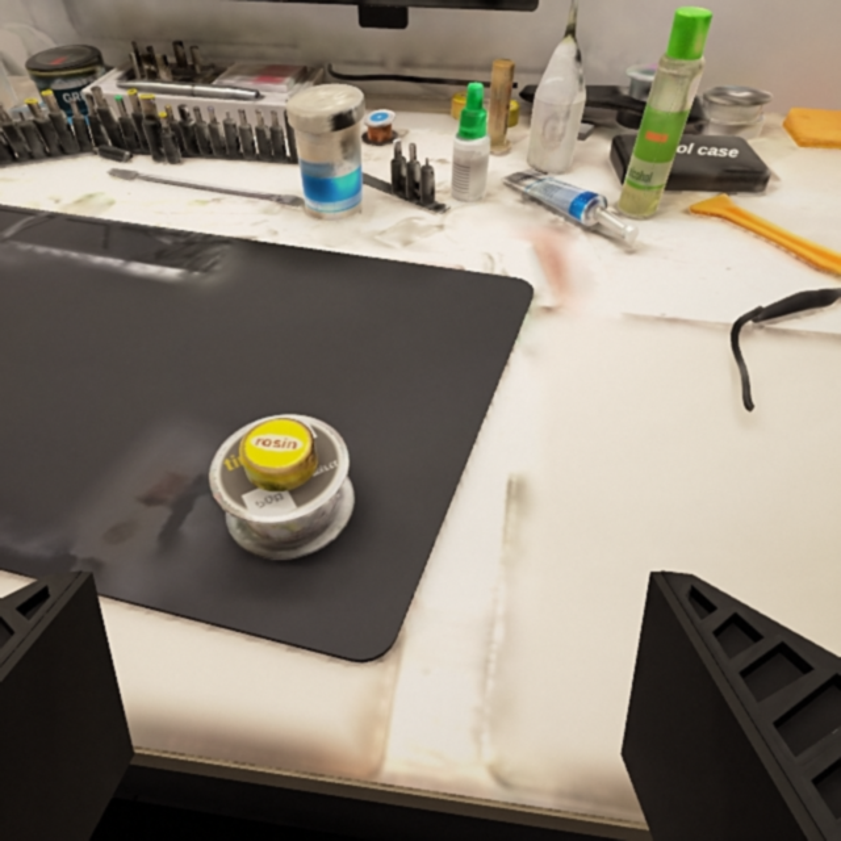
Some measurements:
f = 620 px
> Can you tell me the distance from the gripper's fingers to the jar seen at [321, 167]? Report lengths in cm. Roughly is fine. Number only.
41
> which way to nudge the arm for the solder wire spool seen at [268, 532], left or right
left
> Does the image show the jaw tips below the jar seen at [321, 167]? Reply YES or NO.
YES
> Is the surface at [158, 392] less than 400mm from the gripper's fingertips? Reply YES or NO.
YES
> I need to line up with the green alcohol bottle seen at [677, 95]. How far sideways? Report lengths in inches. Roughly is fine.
right 7
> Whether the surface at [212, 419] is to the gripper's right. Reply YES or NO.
NO
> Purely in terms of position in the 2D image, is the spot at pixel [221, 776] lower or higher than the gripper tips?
lower
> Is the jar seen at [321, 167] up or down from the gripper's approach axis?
up
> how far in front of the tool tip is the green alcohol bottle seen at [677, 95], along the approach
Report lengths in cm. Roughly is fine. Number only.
38
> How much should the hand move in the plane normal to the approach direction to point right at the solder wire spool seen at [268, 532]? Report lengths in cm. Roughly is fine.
left 6, down 9
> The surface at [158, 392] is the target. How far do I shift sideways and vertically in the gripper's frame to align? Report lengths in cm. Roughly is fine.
left 13, down 5
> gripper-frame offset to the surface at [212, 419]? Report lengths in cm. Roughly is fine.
left 10, down 6, forward 23
